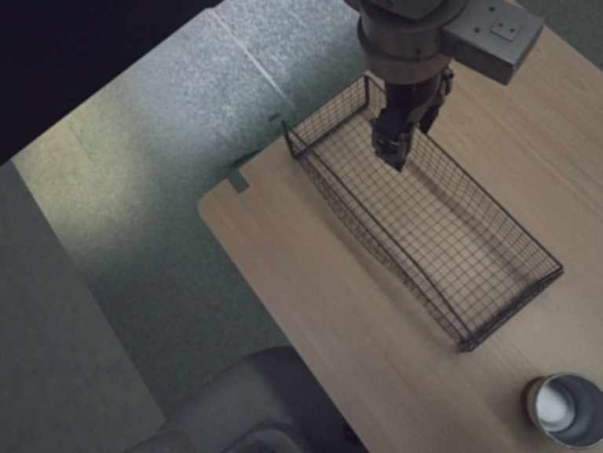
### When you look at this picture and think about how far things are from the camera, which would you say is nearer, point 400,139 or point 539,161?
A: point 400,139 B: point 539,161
A: point 400,139

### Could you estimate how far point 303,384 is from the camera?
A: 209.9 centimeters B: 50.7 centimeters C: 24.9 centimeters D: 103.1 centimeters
D: 103.1 centimeters

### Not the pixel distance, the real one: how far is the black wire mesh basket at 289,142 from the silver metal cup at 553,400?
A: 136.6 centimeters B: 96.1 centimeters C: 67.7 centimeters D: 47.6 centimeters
D: 47.6 centimeters

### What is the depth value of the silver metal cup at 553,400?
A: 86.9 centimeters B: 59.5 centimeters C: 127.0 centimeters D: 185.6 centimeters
B: 59.5 centimeters

